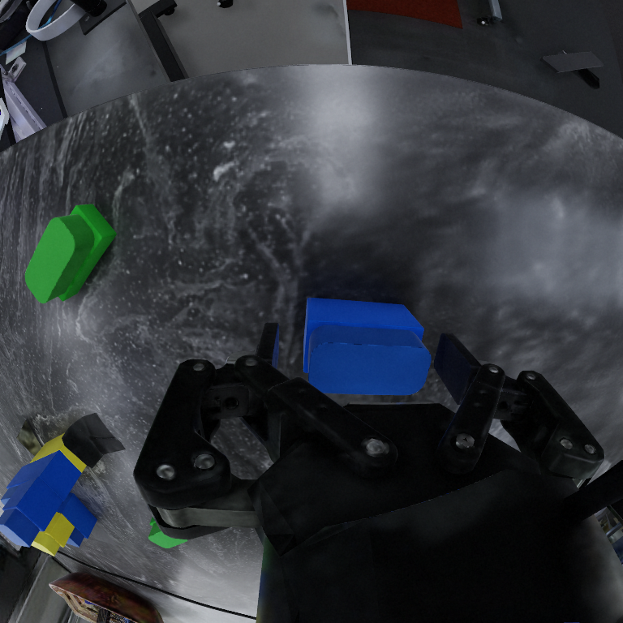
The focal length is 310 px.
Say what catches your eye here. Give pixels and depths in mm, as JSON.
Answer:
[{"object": "blue brick", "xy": [76, 513], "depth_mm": 270}, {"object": "small blue block", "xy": [332, 337], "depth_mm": 142}, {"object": "brown wooden bowl", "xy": [122, 599], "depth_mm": 395}, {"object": "large blue block", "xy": [58, 466], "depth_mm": 186}, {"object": "green block", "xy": [83, 243], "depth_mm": 145}]

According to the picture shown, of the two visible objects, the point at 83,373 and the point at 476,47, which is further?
the point at 476,47

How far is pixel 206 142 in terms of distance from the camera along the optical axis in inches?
6.13

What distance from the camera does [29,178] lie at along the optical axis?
151mm

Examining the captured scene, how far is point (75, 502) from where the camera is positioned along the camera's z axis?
27.8 centimetres

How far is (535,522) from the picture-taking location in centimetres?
2.7

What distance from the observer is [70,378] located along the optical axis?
21.2 cm

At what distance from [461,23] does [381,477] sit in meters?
1.597

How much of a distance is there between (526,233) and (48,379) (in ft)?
1.381

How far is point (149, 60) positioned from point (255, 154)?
30.8 cm

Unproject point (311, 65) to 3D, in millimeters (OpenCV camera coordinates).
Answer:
(0, -144, 140)

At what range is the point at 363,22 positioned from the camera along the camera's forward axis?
82.0 cm

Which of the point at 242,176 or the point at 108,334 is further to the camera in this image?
the point at 108,334

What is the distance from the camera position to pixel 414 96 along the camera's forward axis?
14.7cm

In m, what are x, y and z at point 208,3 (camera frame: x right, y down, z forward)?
(-0.424, -1.262, 0.758)

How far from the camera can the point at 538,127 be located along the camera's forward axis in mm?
148

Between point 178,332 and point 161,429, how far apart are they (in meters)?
0.137

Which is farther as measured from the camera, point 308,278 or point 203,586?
point 203,586
